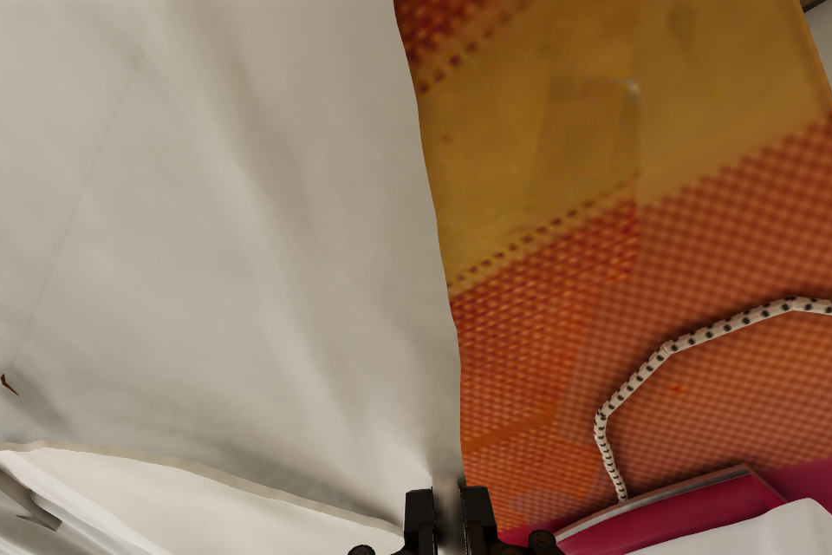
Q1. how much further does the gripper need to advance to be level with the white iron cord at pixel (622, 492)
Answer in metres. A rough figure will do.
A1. 0.09 metres

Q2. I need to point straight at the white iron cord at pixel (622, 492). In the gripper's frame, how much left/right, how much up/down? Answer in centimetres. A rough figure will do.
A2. 11 centimetres to the right; 8 centimetres down

